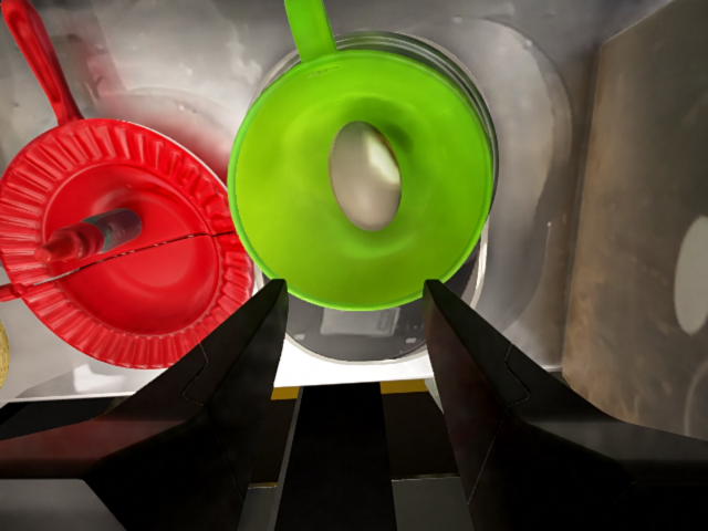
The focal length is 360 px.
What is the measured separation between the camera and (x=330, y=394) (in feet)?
1.991

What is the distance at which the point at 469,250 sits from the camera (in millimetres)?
153

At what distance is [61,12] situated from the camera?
0.219 metres

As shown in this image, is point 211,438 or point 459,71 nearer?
point 211,438

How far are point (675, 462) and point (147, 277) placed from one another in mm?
294

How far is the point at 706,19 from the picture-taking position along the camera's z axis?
0.485ft

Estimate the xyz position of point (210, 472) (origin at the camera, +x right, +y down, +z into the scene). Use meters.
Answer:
(-0.026, 0.038, 0.065)

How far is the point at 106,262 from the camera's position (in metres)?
0.261

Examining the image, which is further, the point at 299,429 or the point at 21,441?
the point at 299,429

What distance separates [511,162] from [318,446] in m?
0.437

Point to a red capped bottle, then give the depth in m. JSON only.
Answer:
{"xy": [125, 224], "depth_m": 0.234}

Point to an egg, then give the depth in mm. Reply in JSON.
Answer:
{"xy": [362, 202], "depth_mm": 173}

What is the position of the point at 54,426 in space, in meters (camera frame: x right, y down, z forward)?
(-0.413, 0.222, 0.494)

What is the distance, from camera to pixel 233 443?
7.4 centimetres

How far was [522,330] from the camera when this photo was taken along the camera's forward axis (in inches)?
11.26

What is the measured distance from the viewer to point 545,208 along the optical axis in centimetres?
25.7

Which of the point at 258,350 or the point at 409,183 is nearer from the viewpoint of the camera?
the point at 258,350

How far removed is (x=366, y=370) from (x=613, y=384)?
0.551ft

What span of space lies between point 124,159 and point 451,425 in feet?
0.769
